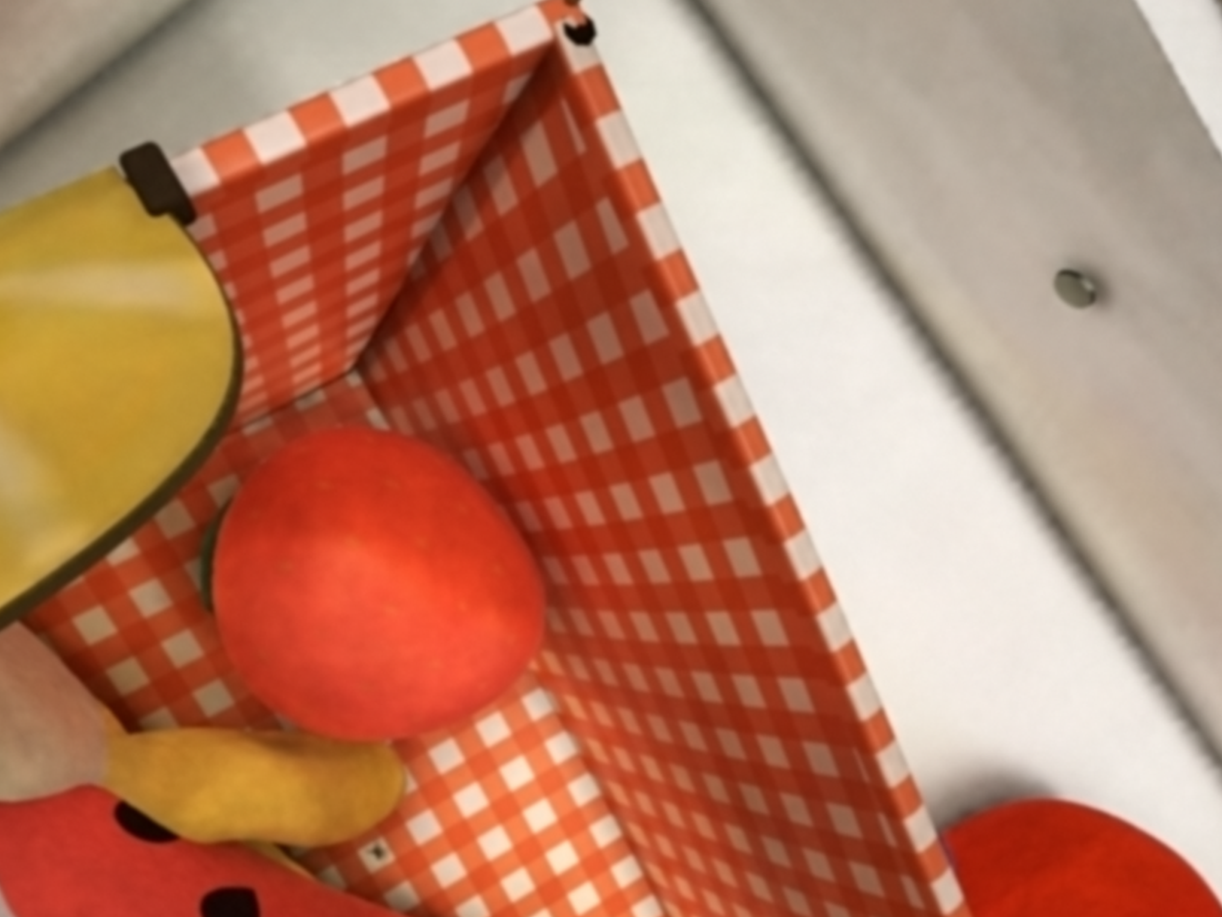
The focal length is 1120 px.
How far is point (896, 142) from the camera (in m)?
0.21
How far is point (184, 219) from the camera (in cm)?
10.9
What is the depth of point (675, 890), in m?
0.23
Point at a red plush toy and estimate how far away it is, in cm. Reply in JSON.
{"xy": [342, 577], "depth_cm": 15.9}
